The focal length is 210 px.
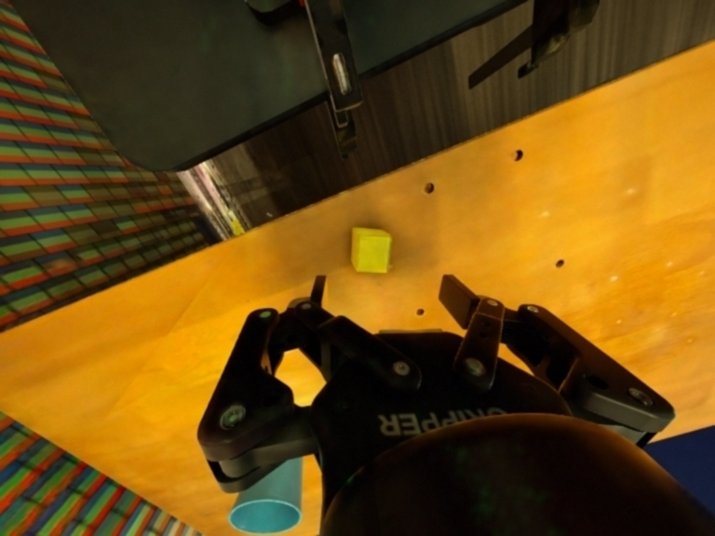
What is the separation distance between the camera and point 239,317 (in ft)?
0.760

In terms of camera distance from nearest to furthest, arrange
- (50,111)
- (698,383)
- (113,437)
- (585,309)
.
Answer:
1. (585,309)
2. (113,437)
3. (698,383)
4. (50,111)

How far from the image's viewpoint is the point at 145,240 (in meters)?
0.550

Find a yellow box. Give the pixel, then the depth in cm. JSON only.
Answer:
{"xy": [374, 243], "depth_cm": 17.9}

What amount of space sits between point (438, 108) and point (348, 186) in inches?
17.09

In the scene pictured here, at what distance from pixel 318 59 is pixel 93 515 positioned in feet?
2.275

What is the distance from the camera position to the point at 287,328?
0.101 meters

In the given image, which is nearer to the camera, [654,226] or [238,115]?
[238,115]

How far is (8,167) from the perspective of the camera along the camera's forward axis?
0.372 metres

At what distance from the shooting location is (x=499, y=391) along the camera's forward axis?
0.228 ft

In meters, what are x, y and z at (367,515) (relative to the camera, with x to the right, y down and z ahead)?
(0.002, 0.039, 0.034)

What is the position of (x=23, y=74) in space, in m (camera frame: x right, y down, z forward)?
(-0.679, -0.393, 0.431)

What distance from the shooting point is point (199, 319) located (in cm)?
22.9

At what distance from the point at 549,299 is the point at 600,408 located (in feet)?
0.768

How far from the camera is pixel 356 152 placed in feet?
2.702

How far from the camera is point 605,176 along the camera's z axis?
0.200 m

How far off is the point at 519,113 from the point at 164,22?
1.093 metres

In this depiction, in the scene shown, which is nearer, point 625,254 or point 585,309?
point 625,254
